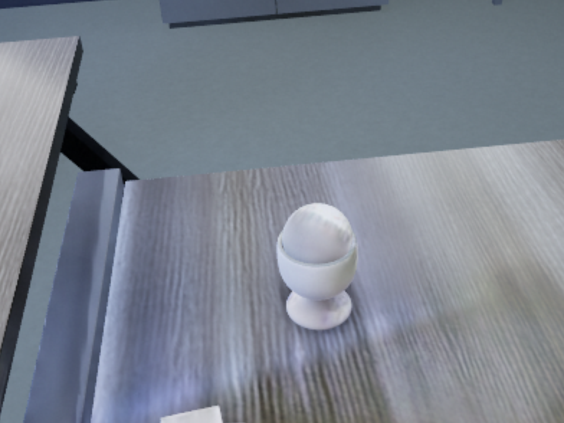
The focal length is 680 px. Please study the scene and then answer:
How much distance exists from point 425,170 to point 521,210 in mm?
86

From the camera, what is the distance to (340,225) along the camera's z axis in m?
0.395

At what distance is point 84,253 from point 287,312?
15.3cm

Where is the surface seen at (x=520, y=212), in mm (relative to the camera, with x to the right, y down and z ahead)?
(179, 1, 517)

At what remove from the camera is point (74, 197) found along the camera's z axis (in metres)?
0.535

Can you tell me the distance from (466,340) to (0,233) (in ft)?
0.897

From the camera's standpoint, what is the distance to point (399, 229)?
0.507 metres

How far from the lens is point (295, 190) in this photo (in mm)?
552

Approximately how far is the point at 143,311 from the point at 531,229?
0.929 ft

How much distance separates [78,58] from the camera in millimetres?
480

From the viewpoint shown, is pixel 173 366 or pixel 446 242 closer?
pixel 173 366

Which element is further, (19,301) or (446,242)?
(446,242)

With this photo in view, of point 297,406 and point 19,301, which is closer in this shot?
point 19,301

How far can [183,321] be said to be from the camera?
44.0 centimetres

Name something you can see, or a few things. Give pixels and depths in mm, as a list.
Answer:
- egg cup (312,294): 405 mm

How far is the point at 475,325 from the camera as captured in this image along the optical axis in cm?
42.7

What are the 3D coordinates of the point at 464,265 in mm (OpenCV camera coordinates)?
(125, 37, 472)

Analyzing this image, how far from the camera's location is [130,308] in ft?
1.481
